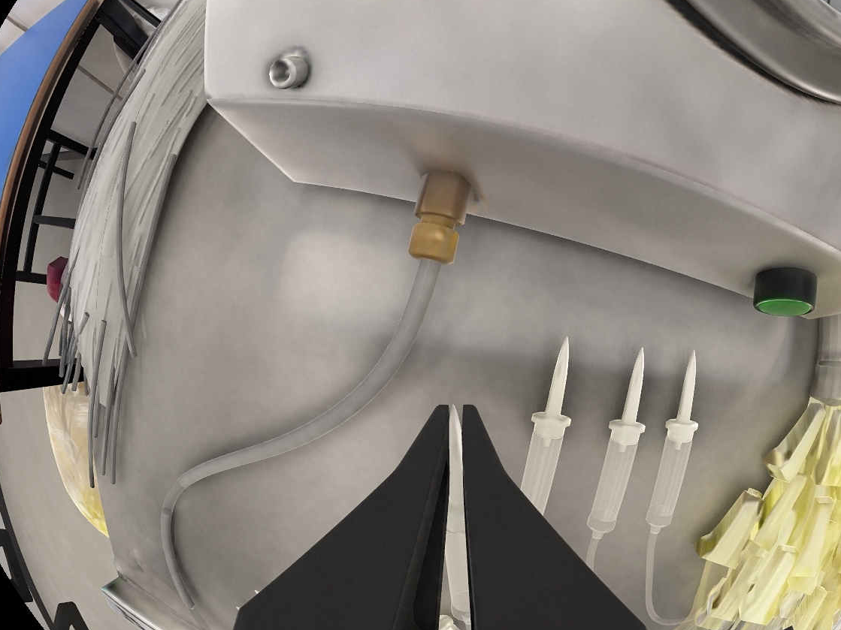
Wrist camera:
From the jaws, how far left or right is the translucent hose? 56 mm left or so.
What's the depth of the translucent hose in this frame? About 116 mm from the camera.
